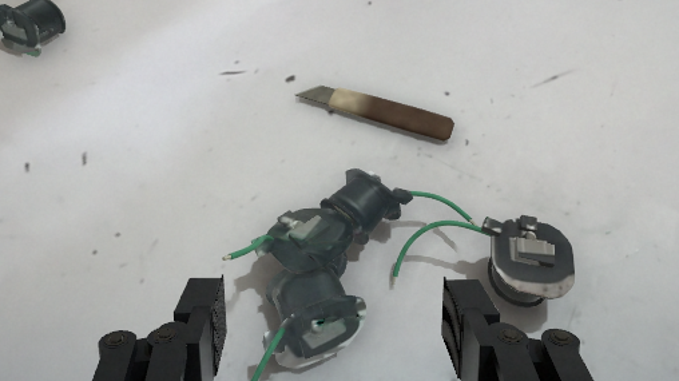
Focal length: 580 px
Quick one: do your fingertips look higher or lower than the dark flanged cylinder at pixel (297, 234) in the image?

In the image, the fingertips appear lower than the dark flanged cylinder at pixel (297, 234).

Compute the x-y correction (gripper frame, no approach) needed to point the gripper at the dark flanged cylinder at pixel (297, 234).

Aligning the claw with the dark flanged cylinder at pixel (297, 234) in gripper coordinates takes 12 millimetres to the left and 33 millimetres down.

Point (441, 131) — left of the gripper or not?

no

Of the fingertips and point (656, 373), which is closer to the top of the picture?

The fingertips are nearer the top of the picture than point (656, 373).

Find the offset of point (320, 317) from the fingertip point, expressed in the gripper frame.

Travel 2 millimetres to the left, 56 millimetres down and 80 millimetres forward.

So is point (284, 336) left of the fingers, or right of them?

Pretty sure it's left.

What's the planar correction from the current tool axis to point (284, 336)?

To center point (284, 336) on the tool axis, the gripper moves 17 millimetres to the left and 64 millimetres down.

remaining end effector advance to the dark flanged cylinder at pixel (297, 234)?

113 millimetres along the approach axis.

